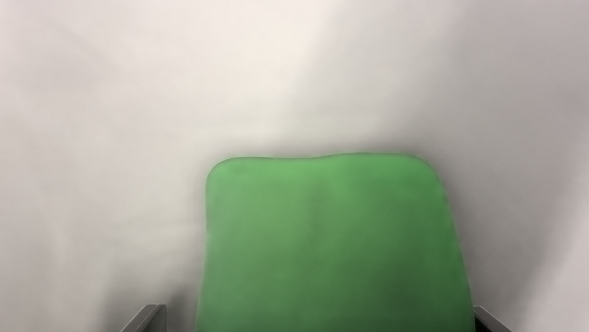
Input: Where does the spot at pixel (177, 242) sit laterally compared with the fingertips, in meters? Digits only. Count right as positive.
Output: -0.049
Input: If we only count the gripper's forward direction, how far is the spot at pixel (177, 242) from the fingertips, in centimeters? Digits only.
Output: 2.1
